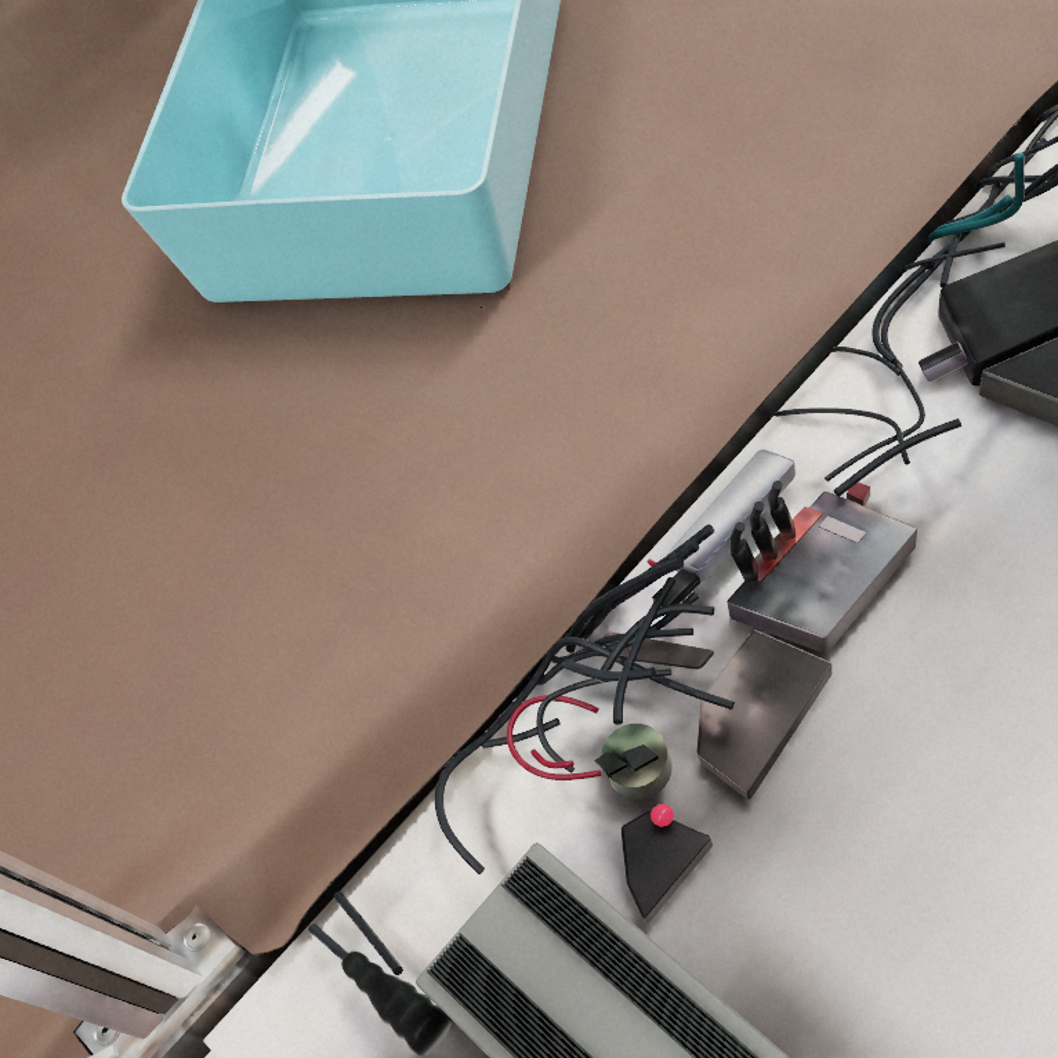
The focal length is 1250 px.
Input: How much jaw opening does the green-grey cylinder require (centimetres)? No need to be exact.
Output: 3 centimeters or so.
